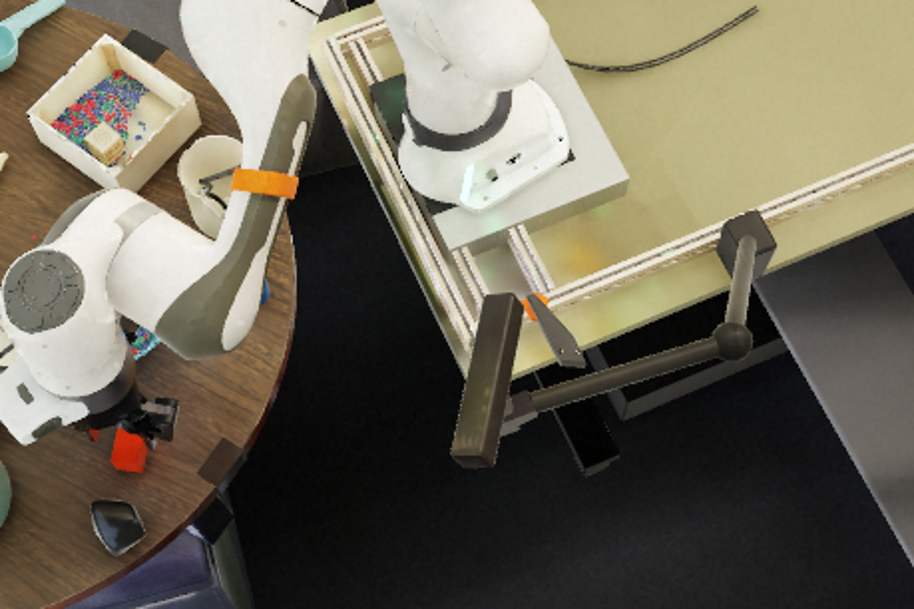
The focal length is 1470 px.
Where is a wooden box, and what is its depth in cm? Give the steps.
Pixel: (170, 132)
Edge pixels: (67, 71), (163, 163)
Apparent size = √((163 - 67)² + (163 - 71)²) = 133 px
Actual size ≈ 14.5 cm
Depth = focal length · actual size / apparent size = 1470 · 14.5 / 133 = 160.3 cm
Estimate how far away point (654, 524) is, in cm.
262.2
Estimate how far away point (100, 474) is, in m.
1.56
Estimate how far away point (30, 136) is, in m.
1.70
